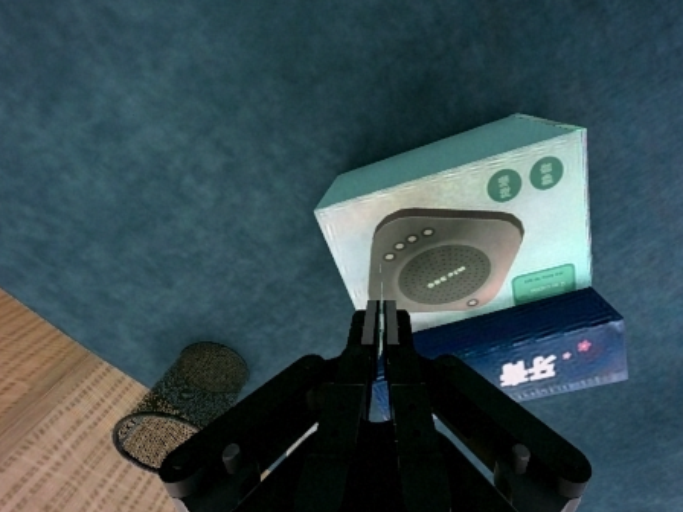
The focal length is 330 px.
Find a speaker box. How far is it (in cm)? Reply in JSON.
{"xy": [509, 211], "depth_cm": 19.7}
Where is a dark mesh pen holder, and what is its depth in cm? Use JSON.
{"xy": [237, 366], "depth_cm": 36.9}
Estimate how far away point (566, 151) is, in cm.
18.2
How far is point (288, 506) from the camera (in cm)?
8.5
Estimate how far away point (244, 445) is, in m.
0.105
